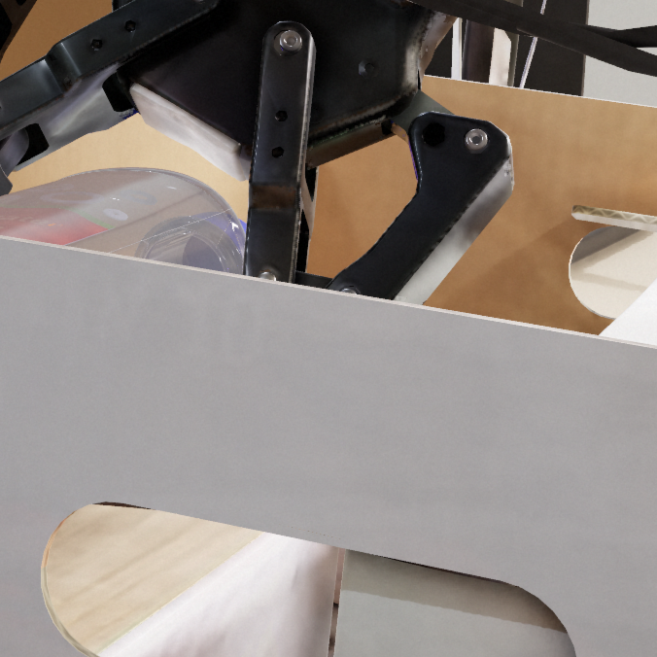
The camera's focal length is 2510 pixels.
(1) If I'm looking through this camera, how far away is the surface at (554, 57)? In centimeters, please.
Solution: 182.2
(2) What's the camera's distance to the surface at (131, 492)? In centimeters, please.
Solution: 44.6
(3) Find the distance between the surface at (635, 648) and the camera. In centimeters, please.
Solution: 41.9
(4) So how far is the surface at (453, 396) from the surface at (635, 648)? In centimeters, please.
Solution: 5.2
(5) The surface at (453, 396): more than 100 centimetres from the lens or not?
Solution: No
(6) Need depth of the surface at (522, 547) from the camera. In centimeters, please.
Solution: 42.3
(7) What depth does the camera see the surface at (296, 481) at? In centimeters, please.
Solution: 43.5
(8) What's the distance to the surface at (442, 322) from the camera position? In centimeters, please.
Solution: 42.2
